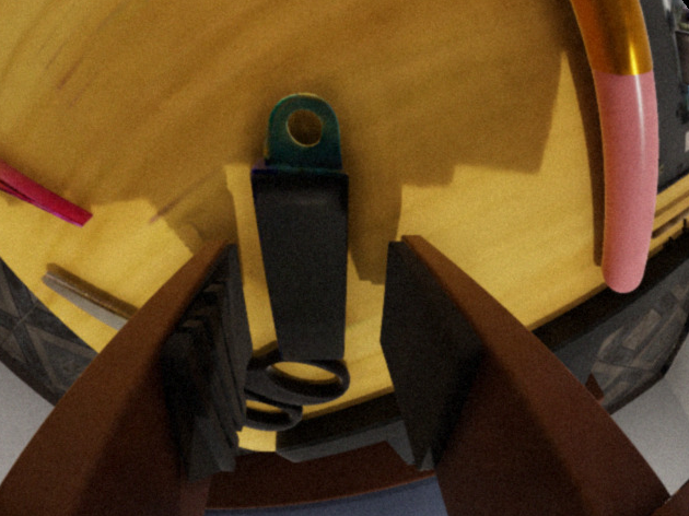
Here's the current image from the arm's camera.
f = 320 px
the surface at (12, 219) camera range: 6.4 cm
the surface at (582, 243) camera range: 7.6 cm
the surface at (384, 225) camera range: 7.3 cm
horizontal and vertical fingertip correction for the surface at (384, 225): 1.6 cm right / 1.2 cm up
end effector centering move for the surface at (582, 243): 8.5 cm right / 1.0 cm up
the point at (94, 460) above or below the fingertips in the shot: below
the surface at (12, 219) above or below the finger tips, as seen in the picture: above
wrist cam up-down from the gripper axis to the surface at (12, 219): 2.2 cm up
